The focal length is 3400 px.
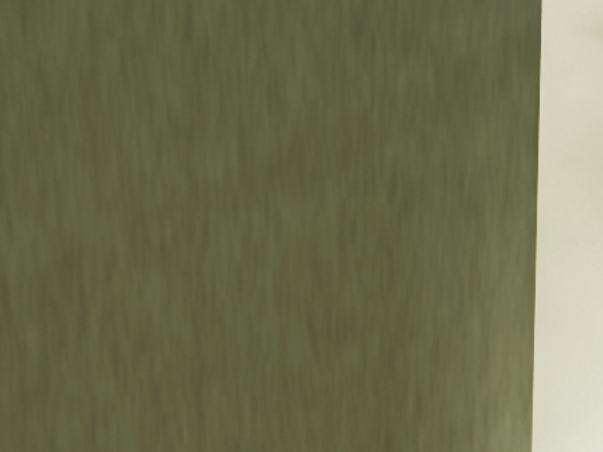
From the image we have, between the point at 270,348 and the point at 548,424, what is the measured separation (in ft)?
0.64

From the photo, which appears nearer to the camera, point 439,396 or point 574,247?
point 439,396

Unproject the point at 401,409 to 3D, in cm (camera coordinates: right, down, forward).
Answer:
(3.2, 5.9, 109.4)

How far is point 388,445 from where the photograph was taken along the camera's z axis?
109.9 cm

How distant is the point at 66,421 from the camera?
1.02m

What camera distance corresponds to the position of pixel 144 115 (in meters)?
0.97

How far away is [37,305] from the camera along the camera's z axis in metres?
0.99

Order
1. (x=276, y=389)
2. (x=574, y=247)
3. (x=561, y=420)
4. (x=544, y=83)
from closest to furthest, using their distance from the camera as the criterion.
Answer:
(x=276, y=389), (x=561, y=420), (x=574, y=247), (x=544, y=83)

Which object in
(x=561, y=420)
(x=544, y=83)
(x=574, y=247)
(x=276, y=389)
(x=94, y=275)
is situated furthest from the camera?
(x=544, y=83)

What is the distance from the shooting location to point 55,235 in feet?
3.21

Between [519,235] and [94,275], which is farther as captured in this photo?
[519,235]

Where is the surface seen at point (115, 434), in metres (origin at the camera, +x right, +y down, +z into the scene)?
(-0.056, 0.063, 1.030)

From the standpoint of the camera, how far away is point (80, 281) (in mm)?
992

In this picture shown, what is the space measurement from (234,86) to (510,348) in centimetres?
16.9

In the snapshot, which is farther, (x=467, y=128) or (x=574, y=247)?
(x=574, y=247)

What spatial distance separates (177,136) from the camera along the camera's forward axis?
0.99m

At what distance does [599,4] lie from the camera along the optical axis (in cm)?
145.2

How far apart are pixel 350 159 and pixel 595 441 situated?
0.22 meters

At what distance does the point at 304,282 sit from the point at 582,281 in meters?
0.26

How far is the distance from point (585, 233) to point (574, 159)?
0.172 feet

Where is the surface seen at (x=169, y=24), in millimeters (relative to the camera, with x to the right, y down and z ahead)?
(-37, -57, 963)

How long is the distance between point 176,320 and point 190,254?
0.02 m

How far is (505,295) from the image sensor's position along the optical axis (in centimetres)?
109.4
